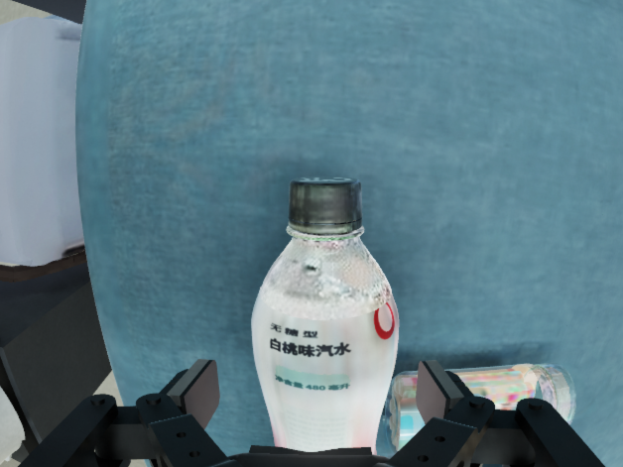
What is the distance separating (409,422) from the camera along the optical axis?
159 millimetres

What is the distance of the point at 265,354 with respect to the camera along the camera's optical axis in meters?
0.140

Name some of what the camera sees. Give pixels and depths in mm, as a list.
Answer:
- plastic bottle [307,378]: 131 mm

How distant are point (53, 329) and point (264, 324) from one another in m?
0.310

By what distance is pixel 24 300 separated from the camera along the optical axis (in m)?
0.306

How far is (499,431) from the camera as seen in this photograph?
84mm

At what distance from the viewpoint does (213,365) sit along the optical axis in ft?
0.450

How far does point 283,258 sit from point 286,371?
0.150ft

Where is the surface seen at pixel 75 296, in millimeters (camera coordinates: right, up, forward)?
(-273, -69, 347)

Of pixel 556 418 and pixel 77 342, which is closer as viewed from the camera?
pixel 556 418

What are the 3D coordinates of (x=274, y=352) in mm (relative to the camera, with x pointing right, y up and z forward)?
(-15, -47, 135)

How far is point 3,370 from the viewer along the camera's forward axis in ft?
0.749

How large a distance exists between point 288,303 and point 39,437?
353 millimetres

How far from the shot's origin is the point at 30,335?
26.4 cm

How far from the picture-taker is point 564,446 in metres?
0.062

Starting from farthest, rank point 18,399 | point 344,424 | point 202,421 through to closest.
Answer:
point 18,399 > point 344,424 > point 202,421

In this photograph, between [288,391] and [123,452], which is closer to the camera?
[123,452]

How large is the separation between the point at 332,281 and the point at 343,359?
0.099ft
